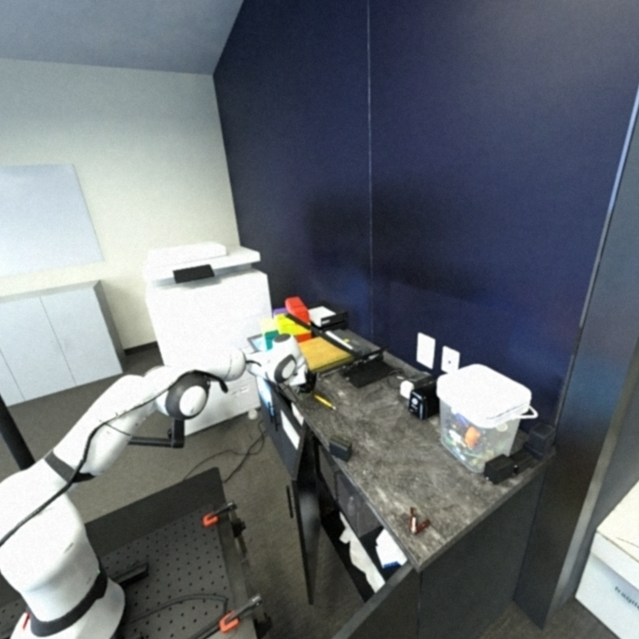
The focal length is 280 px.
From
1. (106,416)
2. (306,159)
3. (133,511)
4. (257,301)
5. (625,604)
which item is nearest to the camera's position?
(106,416)

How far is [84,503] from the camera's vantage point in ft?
5.753

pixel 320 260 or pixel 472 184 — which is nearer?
pixel 472 184

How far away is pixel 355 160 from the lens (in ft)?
4.604

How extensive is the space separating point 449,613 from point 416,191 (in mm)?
1463

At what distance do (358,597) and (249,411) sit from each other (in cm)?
136.6

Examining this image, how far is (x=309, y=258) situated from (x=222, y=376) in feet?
4.865

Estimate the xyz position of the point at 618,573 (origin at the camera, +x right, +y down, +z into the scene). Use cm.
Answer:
(104.8, 89.9, 123.0)

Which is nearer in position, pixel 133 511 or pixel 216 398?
pixel 133 511

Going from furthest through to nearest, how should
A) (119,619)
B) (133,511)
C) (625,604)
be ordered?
(625,604) > (133,511) > (119,619)

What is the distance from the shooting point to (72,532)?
1.578 feet

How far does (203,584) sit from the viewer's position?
75.4 centimetres

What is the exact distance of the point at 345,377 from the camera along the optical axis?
142.2 centimetres

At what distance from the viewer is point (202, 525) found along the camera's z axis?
0.879 metres

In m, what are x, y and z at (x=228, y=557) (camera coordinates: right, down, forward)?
(-0.277, 0.648, 0.819)

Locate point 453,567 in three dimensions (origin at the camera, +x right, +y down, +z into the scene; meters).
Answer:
(0.356, 0.695, 0.918)

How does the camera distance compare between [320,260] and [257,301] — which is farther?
[257,301]

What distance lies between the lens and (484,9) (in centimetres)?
79.0

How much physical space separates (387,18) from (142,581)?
2025 millimetres

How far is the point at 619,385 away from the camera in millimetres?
847

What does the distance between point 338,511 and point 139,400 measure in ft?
4.452

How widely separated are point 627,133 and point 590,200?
145 mm

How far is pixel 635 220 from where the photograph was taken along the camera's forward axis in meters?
0.715
